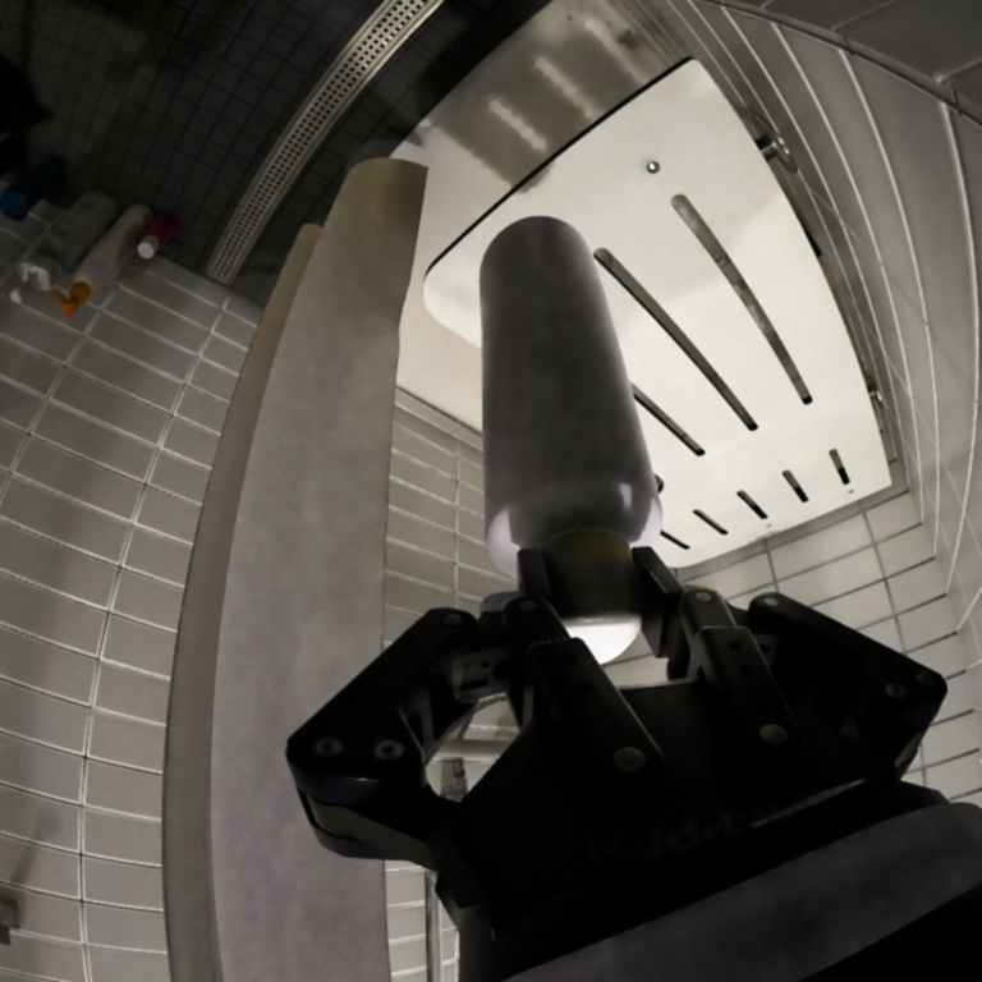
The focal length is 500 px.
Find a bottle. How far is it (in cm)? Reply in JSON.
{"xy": [572, 379], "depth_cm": 17.2}
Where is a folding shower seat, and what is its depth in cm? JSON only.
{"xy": [628, 165], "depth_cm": 33.9}
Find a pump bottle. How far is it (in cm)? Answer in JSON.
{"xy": [60, 253], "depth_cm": 58.8}
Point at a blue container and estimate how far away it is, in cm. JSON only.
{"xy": [36, 191], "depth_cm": 55.2}
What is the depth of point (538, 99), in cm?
65.0
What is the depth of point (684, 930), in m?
0.027
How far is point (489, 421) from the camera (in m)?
0.194
